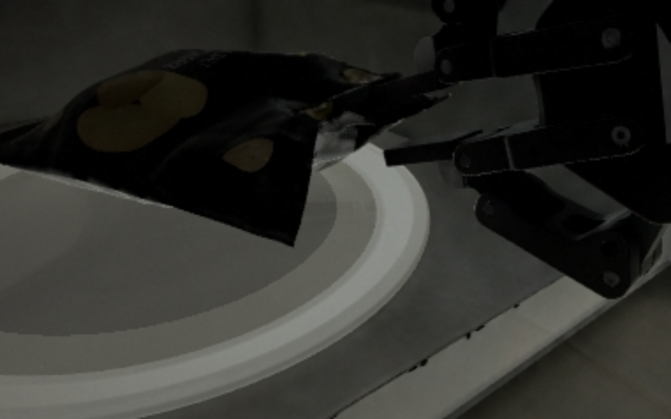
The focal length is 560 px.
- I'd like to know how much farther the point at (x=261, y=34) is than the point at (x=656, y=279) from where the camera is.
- About 16.2 centimetres
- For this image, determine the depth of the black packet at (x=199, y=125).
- About 21.0 centimetres
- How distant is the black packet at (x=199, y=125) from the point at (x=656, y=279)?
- About 27.0 centimetres
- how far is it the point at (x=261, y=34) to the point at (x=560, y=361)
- About 35.2 centimetres
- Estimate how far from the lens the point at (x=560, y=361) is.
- About 25.6 centimetres
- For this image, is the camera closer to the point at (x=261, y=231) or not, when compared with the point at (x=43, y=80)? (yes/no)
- Yes
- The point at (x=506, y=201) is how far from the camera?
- About 19.3 centimetres
